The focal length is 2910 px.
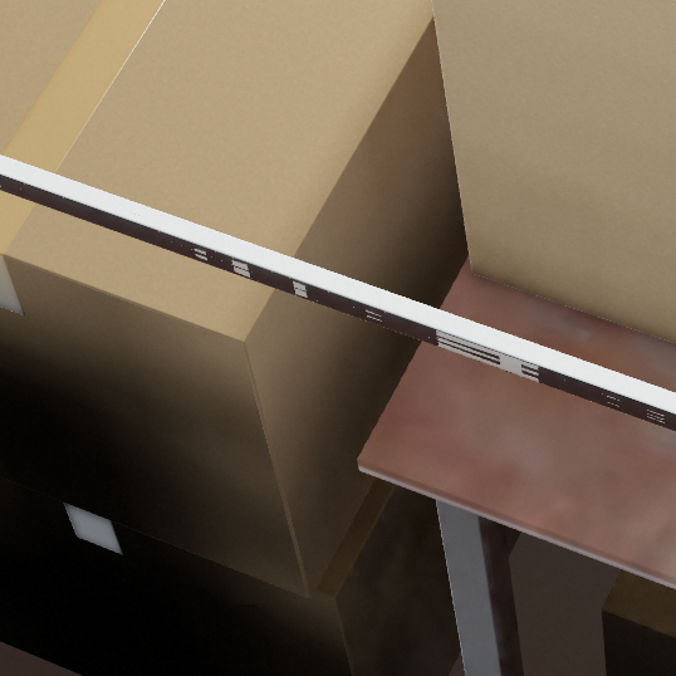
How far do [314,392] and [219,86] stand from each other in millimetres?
266

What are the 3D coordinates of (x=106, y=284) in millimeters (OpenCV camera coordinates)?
(-180, -42, 2266)

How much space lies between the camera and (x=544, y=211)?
225.2 cm

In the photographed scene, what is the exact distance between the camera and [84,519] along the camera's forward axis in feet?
8.863

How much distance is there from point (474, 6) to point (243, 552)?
2.232 ft

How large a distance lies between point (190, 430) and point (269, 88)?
0.951 ft

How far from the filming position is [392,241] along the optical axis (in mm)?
2465

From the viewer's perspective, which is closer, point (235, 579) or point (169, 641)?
point (235, 579)

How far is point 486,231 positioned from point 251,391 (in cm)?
22.7

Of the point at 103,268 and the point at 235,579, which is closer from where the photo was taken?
the point at 103,268

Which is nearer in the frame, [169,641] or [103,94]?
[103,94]

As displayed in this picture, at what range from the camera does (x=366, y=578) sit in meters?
2.646

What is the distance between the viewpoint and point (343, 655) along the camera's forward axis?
2683 millimetres

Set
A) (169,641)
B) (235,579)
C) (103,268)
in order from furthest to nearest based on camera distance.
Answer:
(169,641) > (235,579) > (103,268)

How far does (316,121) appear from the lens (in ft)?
7.637

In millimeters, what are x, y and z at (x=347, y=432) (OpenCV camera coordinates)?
(8, 82, 2523)

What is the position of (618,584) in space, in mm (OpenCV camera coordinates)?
(256, 225, 2652)

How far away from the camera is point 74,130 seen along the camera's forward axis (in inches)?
92.50

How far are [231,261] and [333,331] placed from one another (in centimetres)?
34.7

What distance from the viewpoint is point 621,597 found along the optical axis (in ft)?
8.679

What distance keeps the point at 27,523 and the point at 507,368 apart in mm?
884

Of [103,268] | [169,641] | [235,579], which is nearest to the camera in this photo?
[103,268]

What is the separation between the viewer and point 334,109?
2.332 m
